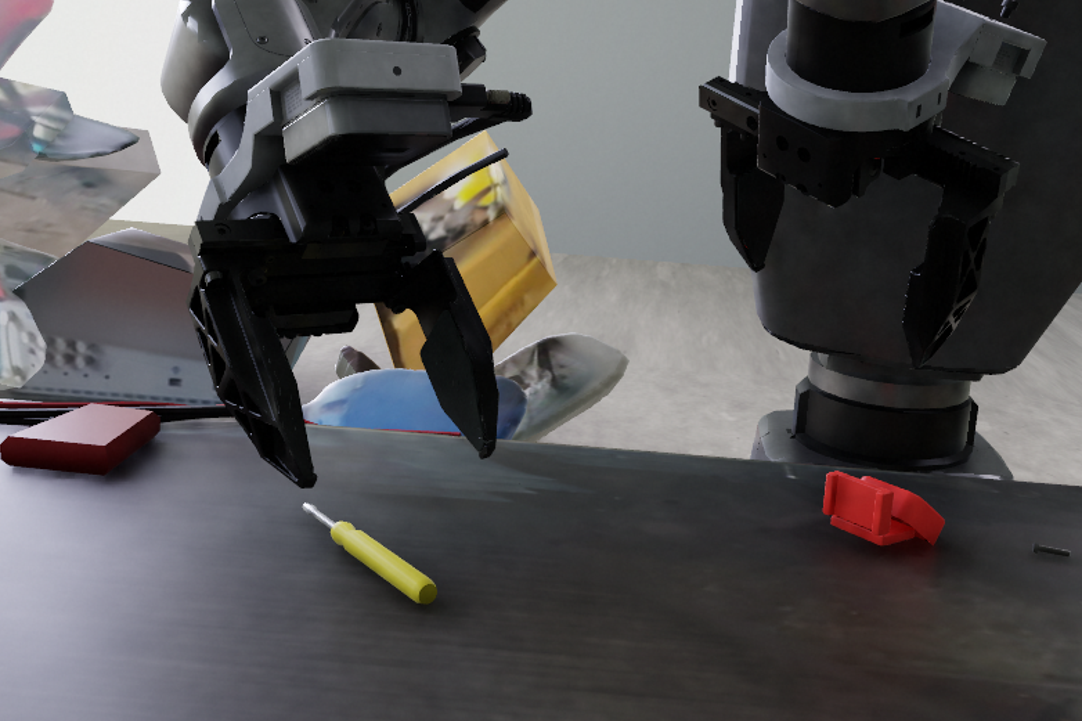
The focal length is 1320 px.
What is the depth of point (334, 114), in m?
0.39
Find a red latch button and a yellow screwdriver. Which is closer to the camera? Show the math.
Red latch button: pixel (861, 514), depth: about 48.4 cm
Yellow screwdriver: pixel (374, 561), depth: about 42.9 cm
Depths: 42.9 < 48.4
Closer: yellow screwdriver
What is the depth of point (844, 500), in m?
0.49
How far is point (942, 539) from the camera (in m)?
0.51
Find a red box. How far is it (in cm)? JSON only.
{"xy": [60, 444], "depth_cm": 50.5}
